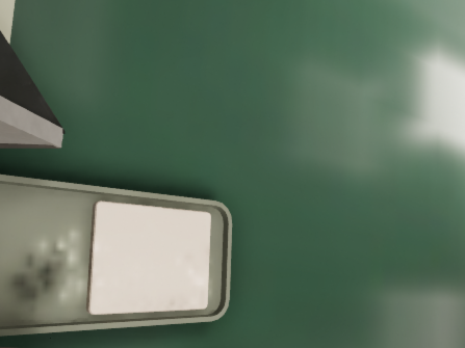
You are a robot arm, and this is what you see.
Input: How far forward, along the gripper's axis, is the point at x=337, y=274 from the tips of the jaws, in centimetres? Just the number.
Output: 13.1
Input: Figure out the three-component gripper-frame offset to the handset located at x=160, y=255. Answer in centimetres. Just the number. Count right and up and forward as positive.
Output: +3.2, -0.2, +4.1
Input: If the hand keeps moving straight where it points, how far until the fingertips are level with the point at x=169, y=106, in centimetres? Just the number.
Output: 5.6
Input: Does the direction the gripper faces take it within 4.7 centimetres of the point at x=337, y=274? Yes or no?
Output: No.
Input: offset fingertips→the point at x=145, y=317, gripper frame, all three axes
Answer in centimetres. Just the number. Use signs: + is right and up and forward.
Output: +2.6, -2.6, +4.0
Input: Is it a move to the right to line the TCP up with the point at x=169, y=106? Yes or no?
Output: Yes.
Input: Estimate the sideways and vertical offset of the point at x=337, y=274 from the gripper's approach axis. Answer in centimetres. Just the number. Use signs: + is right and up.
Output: +10.2, -1.2
